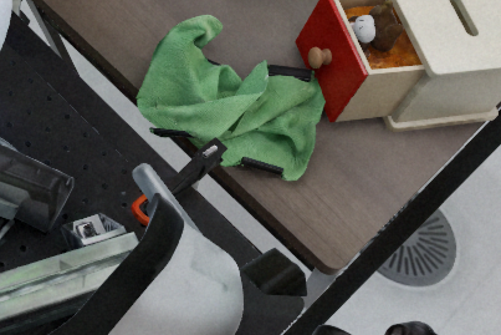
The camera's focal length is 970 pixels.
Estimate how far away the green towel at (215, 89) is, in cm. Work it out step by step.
Physical size ≈ 19.3 cm
Edge pixels: (151, 60), (315, 136)
Size in the image = √((315 - 151)² + (136 - 60)²) = 181 px
Depth = focal length × physical size / size in the image = 970 × 19.3 / 181 = 103.4 cm
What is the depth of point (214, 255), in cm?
71.3
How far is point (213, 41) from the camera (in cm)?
111.1
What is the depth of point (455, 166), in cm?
125.8
